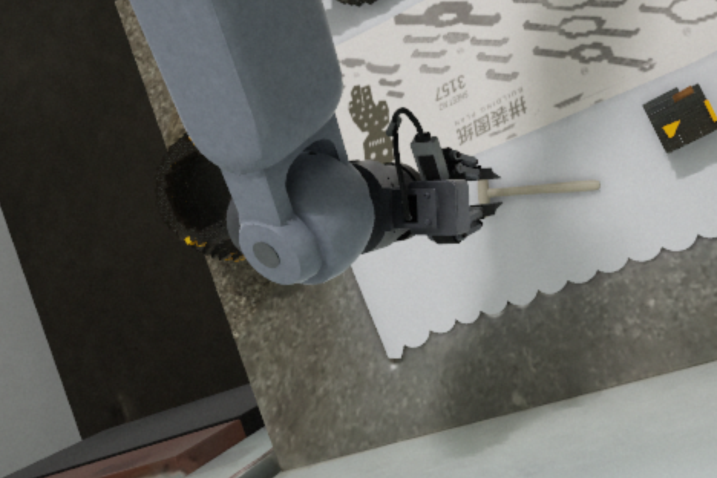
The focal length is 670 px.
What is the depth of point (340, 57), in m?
0.81
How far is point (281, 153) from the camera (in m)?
0.42
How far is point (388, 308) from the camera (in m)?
0.83
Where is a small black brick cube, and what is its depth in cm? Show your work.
Location: (690, 126)
Endpoints: (669, 90), (694, 140)
Span in pixels = sqrt((694 - 669)^2 + (140 - 90)^2) = 56 px
Actual span: about 5.8 cm
Depth = focal length * actual span / span in pixels = 670 * 5.8 / 56 = 69.4 cm
